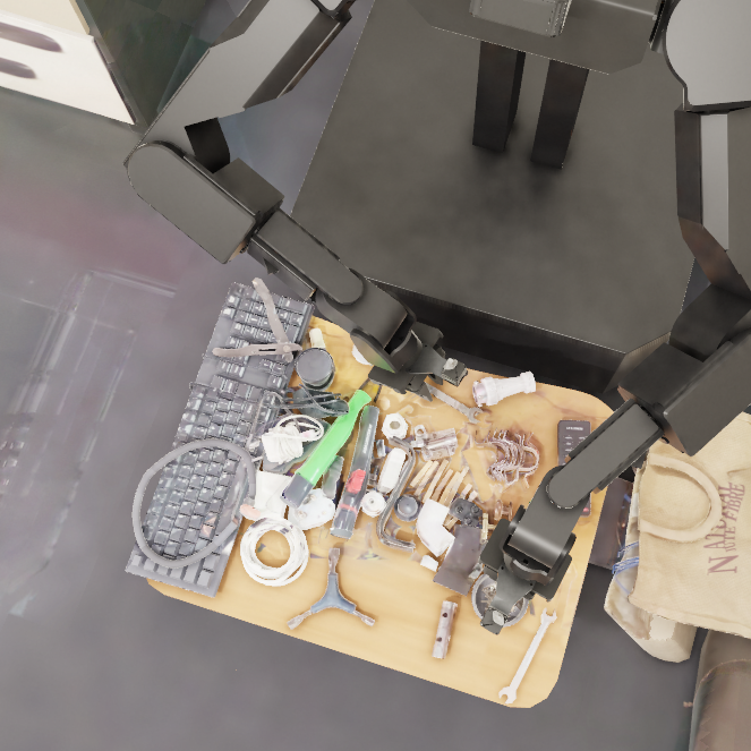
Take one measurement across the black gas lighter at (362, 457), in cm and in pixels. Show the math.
Actual size ≈ 19.0 cm
Edge pixels: (341, 537), (376, 406)
Apparent size = √((376 - 341)² + (537 - 406)²) = 136 px
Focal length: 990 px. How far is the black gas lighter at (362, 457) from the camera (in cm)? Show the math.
Distance from the camera = focal length × actual size / apparent size = 990 × 19.0 / 136 = 138.3 cm
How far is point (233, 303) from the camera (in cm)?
144.6
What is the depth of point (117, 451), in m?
1.649
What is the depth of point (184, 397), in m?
1.678
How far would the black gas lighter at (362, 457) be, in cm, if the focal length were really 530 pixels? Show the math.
Distance from the camera = focal length × actual size / apparent size = 530 × 19.0 / 136 = 74.0 cm
